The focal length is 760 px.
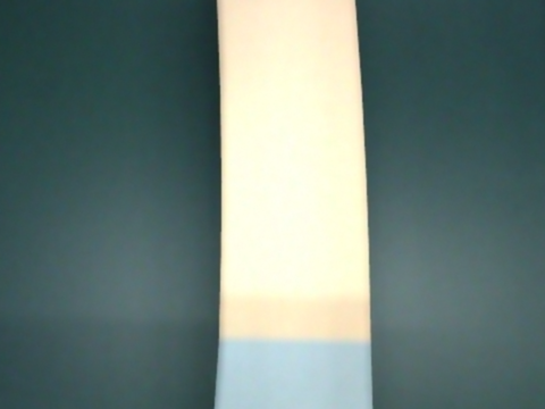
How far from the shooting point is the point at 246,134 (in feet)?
0.357

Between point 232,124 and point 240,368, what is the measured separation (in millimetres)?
34

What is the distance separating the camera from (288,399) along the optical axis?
3.98 inches

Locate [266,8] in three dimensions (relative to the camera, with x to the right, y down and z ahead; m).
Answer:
(-0.001, -0.029, 0.112)

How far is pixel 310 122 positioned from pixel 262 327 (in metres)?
0.030

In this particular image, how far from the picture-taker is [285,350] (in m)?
0.103

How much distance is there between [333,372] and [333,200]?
0.024 m

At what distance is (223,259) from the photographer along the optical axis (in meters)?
0.106

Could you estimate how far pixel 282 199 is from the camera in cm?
10.7

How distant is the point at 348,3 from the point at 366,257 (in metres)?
0.038

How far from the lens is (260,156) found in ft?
0.355

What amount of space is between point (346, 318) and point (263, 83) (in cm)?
3.5

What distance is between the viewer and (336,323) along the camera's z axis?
0.104 m

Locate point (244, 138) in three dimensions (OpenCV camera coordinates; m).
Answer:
(-0.004, -0.009, 0.109)

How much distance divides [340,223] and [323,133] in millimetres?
13

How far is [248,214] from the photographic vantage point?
0.107 metres

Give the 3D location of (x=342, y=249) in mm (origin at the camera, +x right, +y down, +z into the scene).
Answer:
(10, 6, 106)

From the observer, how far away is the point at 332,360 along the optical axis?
0.336 ft
